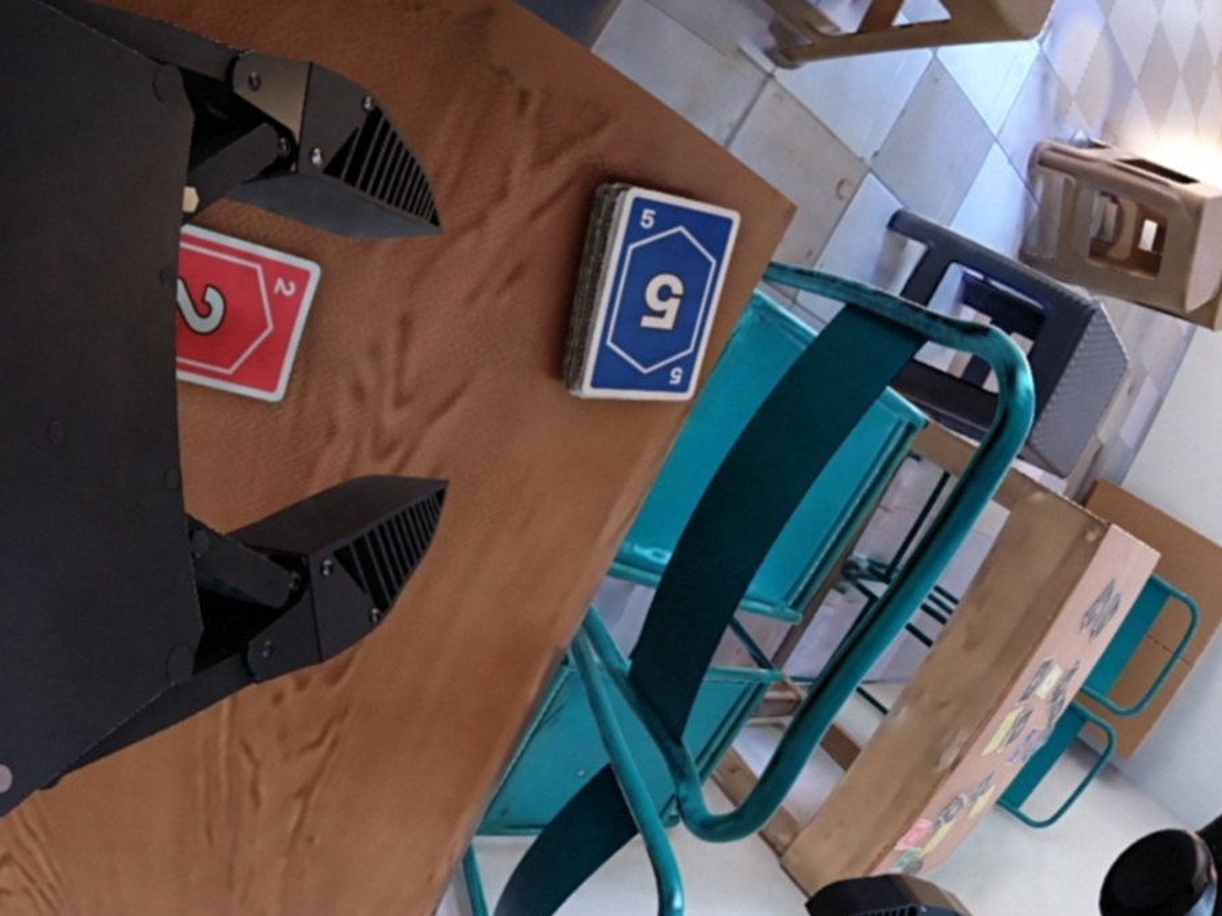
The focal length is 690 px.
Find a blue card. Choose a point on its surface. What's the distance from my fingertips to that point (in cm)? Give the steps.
Where the fingertips would meet: at (414, 356), depth ≈ 17.5 cm
Blue card: at (676, 270), depth ≈ 26.8 cm
Forward = object depth - fingertip depth = 26.8 - 17.5 = 9.3 cm
Right of the fingertips ≈ 6.7 cm
Down from the fingertips ≈ -4.6 cm
Straight-line distance = √(forward² + right² + down²) = √(9.3² + 6.7² + (-4.6)²) = 12.4 cm
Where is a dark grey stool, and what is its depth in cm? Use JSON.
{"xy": [1064, 377], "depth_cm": 103.0}
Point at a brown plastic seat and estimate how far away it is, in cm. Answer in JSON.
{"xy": [1106, 271], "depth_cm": 144.7}
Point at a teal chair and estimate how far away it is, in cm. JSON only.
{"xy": [739, 488], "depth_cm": 48.3}
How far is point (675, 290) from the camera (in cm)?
27.1
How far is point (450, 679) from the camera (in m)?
0.322
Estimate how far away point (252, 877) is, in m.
0.297
